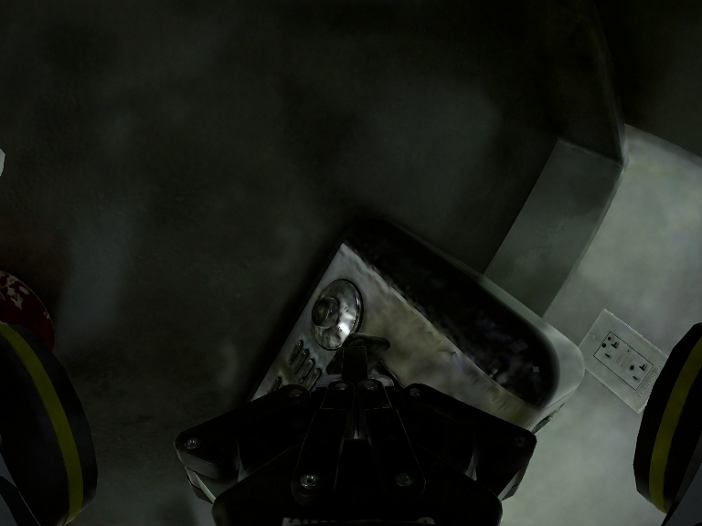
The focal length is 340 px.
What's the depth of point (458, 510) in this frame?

~0.07 m

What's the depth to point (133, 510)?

~0.30 m

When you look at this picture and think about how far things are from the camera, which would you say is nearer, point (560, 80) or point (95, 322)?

point (95, 322)

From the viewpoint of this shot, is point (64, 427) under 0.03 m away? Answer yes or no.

yes

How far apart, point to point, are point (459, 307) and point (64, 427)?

~0.18 m

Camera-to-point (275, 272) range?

~0.25 m

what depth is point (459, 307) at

~0.17 m

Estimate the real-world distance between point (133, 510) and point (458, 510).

~0.48 m

